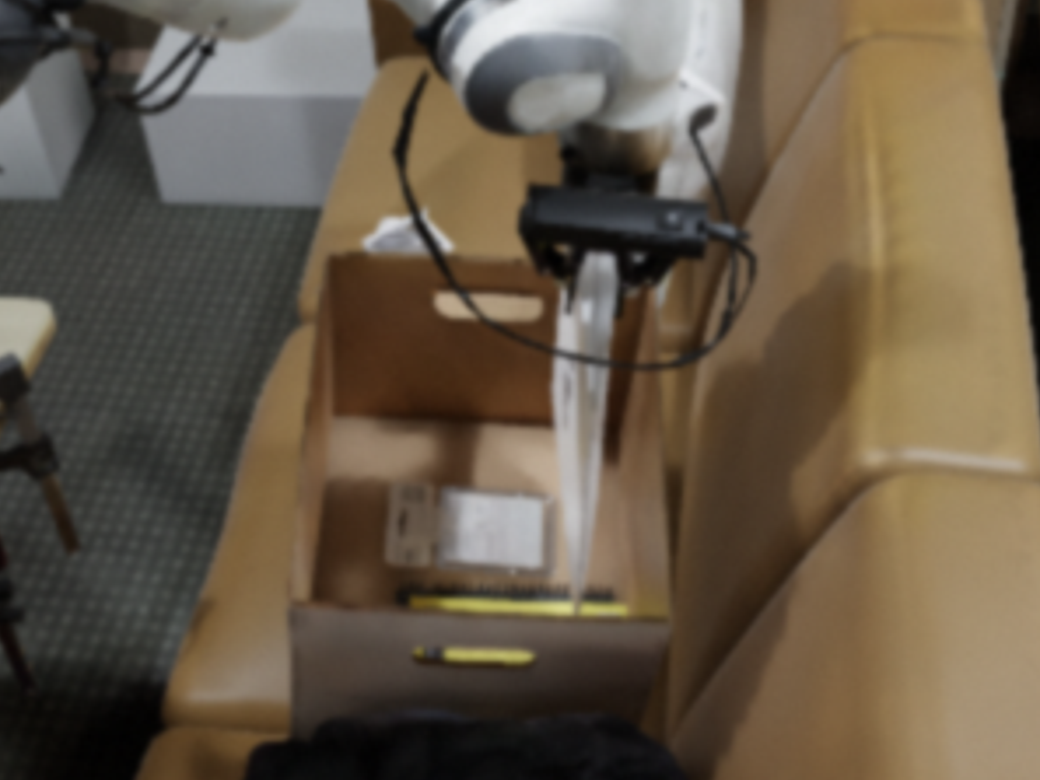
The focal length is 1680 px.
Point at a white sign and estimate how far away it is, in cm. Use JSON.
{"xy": [586, 435], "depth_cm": 128.1}
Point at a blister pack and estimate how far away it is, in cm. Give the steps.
Location: (516, 515)
Opposite edges: (389, 523), (555, 535)
Apparent size = √((555 − 389)² + (535 − 523)²) = 166 px
Real size ≈ 16.7 cm
Distance = focal length × real size / apparent size = 1680 × 16.7 / 166 = 169.0 cm
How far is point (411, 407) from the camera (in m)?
1.766
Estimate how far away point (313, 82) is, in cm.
276.5
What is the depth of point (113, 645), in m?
2.252
